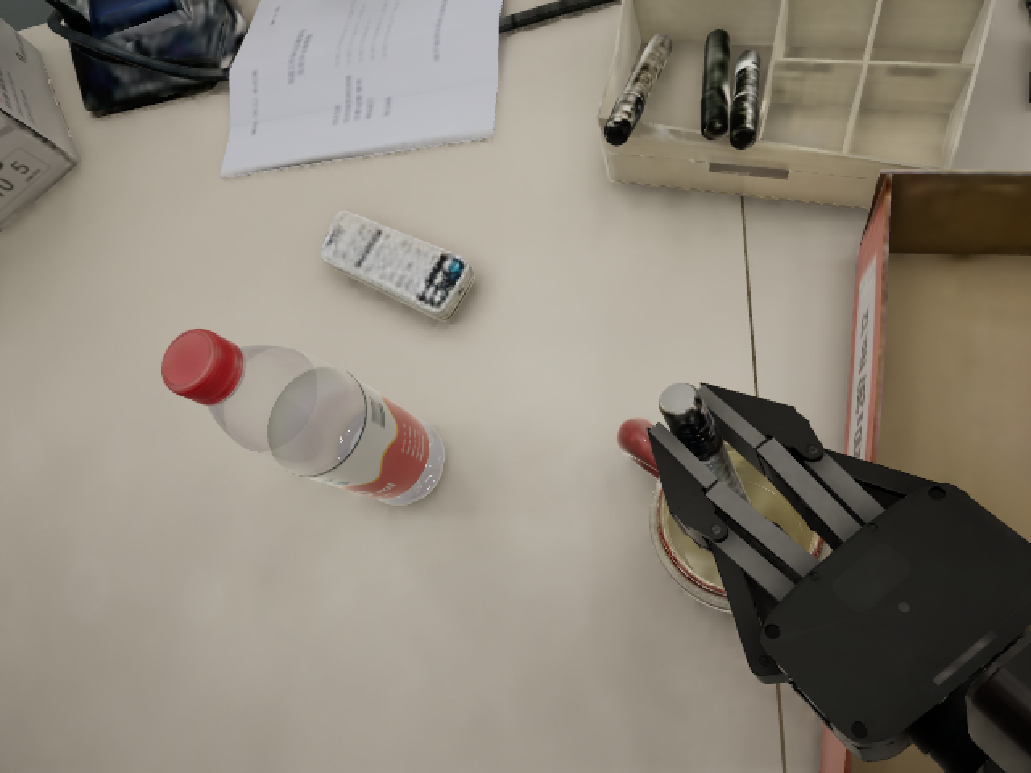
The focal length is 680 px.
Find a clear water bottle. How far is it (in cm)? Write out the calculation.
Position in the image: (327, 403)
Edges: (307, 478), (354, 377)
Size in the image = sqrt((354 - 307)**2 + (478 - 377)**2) = 111 px
Actual size ~ 6.3 cm
Depth = focal length * actual size / size in the image = 680 * 6.3 / 111 = 38.6 cm
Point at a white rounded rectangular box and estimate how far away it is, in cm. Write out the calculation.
Position in the image: (430, 269)
Edges: (382, 293), (410, 235)
Size in the image = sqrt((410 - 382)**2 + (293 - 235)**2) = 64 px
Actual size ~ 5.1 cm
Depth = focal length * actual size / size in the image = 680 * 5.1 / 64 = 54.2 cm
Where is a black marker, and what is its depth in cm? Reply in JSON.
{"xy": [748, 73], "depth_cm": 45.2}
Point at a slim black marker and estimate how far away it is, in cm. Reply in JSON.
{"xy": [719, 55], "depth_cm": 46.3}
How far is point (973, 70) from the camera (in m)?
0.393
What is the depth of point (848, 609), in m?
0.210
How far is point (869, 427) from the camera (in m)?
0.363
